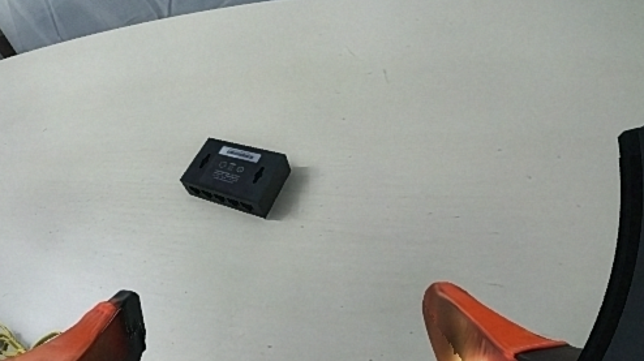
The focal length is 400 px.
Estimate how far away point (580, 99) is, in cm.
31.5
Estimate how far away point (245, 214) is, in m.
0.337
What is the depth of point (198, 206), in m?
0.356
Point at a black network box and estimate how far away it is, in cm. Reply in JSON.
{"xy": [244, 187], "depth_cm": 32.7}
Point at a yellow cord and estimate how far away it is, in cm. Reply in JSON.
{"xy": [13, 340], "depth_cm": 27.8}
